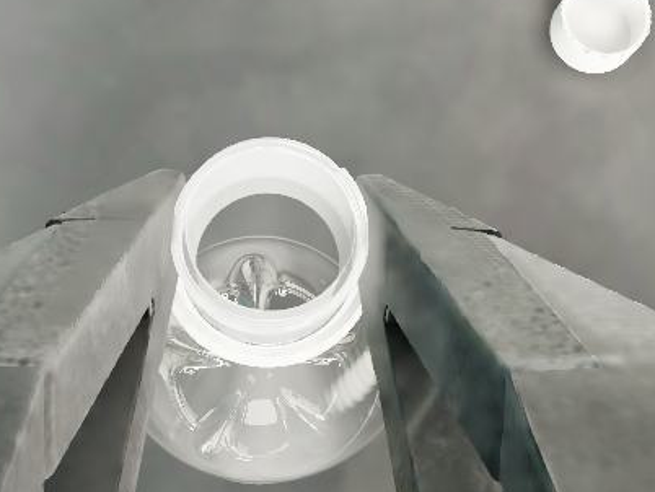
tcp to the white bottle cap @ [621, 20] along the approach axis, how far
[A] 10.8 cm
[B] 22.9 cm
[B] 22.9 cm
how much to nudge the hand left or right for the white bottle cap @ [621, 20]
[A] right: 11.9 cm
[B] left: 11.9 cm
[A] right: 11.9 cm
